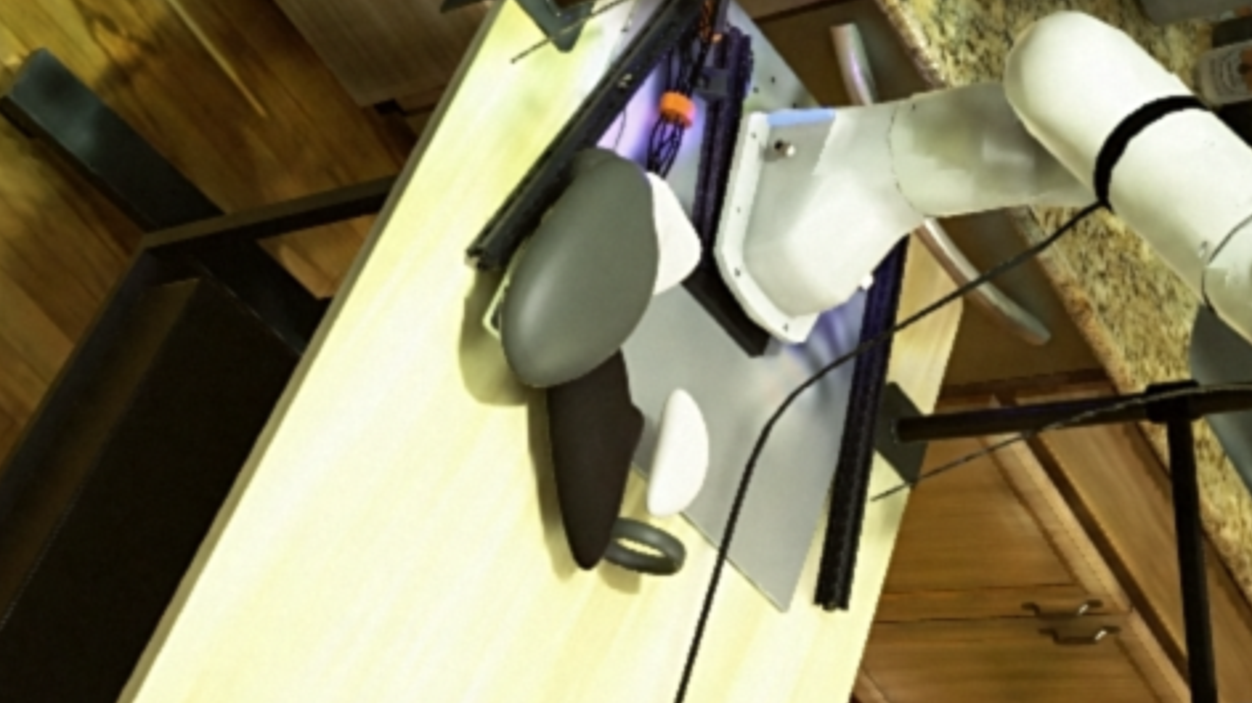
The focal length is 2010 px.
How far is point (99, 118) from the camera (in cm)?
227.7
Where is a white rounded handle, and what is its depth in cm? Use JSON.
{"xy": [685, 481], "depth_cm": 161.6}
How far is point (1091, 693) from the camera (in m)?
2.92
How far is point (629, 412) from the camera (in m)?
1.61
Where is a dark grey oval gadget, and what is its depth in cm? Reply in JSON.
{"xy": [571, 338], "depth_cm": 153.8}
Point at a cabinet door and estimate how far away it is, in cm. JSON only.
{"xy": [990, 680], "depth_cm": 299.0}
